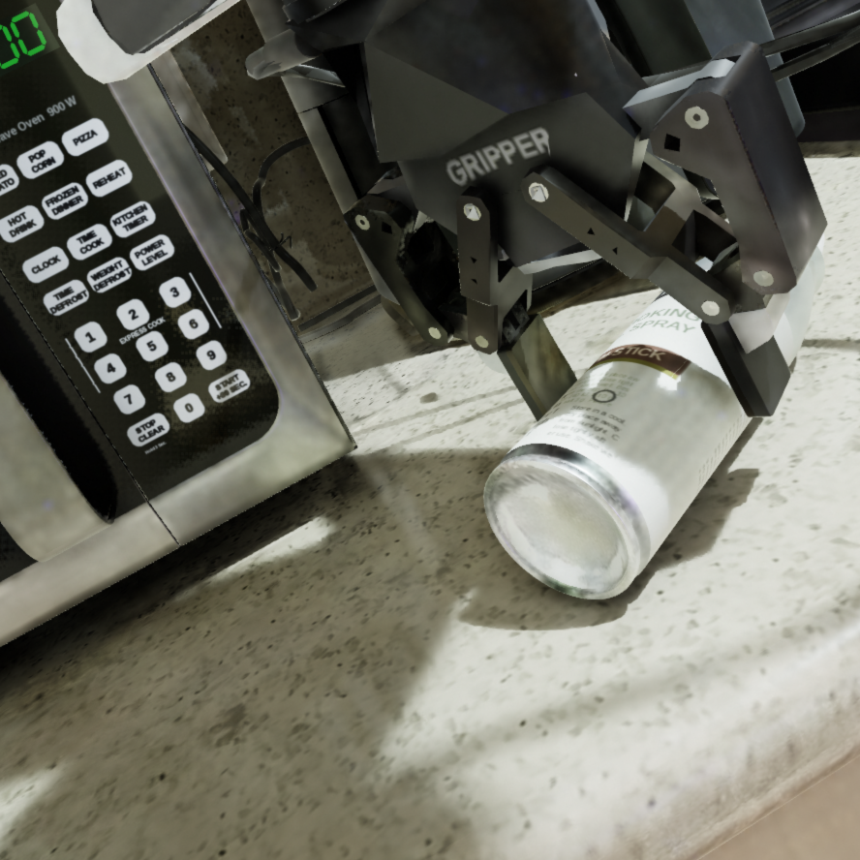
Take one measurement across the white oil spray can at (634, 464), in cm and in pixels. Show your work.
Actual size ≈ 5.0 cm
Edge pixels: (560, 397), (685, 510)
Size in the image = √((685 - 560)² + (510 - 397)²) = 169 px
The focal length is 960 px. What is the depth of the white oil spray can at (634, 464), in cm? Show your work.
Distance from the camera = focal length · actual size / size in the image = 960 · 5.0 / 169 = 28.4 cm
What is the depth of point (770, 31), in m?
0.56
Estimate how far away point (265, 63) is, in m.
0.29
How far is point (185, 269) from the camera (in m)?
0.39
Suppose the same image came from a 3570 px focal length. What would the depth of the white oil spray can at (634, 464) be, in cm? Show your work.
Distance from the camera = focal length · actual size / size in the image = 3570 · 5.0 / 169 = 105.6 cm
